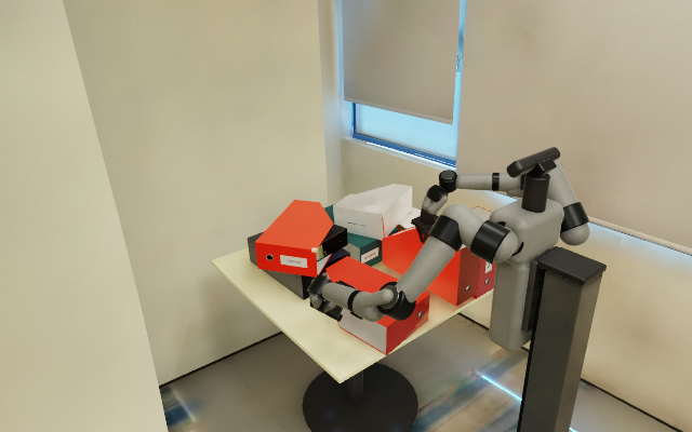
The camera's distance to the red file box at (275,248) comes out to 1.9 metres.
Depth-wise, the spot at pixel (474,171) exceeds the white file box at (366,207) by 0.5 metres.
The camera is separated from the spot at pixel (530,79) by 2.3 metres.
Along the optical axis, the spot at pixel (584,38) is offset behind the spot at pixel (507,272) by 0.7 metres.
